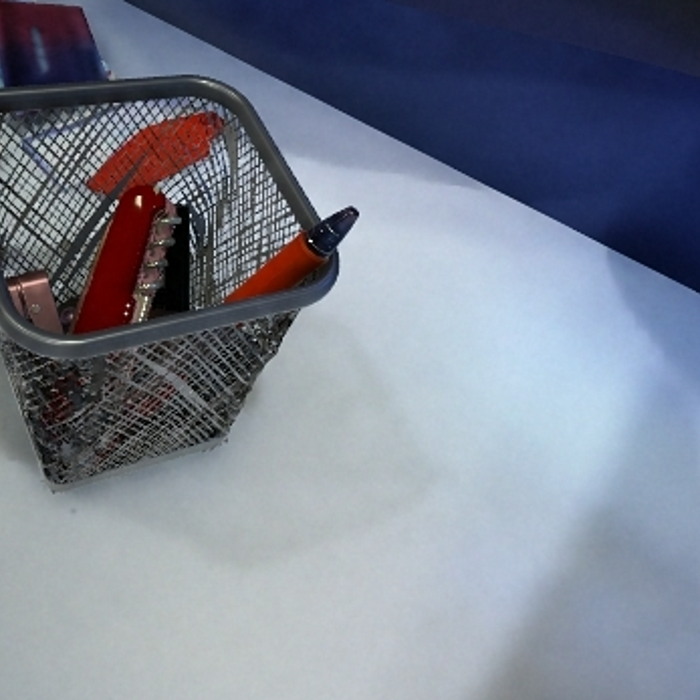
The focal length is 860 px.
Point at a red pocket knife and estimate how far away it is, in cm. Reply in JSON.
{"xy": [146, 241], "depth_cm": 29.5}
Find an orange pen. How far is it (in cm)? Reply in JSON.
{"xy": [297, 261], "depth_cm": 24.9}
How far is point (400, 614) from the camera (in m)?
0.317
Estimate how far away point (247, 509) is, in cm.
32.3
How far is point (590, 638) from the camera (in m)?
0.334
